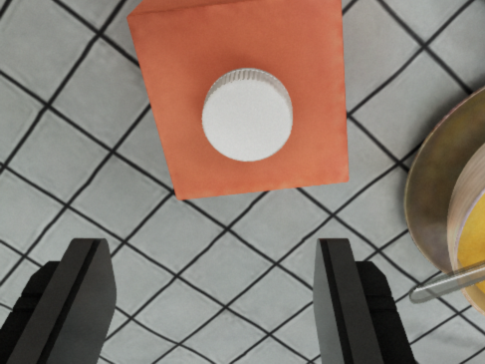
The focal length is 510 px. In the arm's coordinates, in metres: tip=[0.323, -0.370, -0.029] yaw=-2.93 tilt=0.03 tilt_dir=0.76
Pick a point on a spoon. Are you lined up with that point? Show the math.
Spoon: at (484, 271)
Going straight down, the gripper lands at: (229, 155)
Offset right in the picture: about 0.108 m
Offset up in the picture: about -0.068 m
Picture right, in the arm's axes = (cos(yaw), sin(yaw)) = (cos(-2.93), sin(-2.93)) = (-0.978, -0.210)
Picture up, in the arm's axes = (-sin(yaw), cos(yaw)) = (0.210, -0.978)
Move = offset right * picture right + offset up * picture up = 0.108 * (-0.978, -0.210) + (-0.068) * (0.210, -0.978) = (-0.120, 0.044) m
New position = tip + move = (0.323, -0.370) + (-0.120, 0.044) = (0.203, -0.326) m
Distance to move = sqrt((-0.120)^2 + 0.044^2) = 0.128 m
Lined up (within 0.02 m)? 0.128 >= 0.02, so no
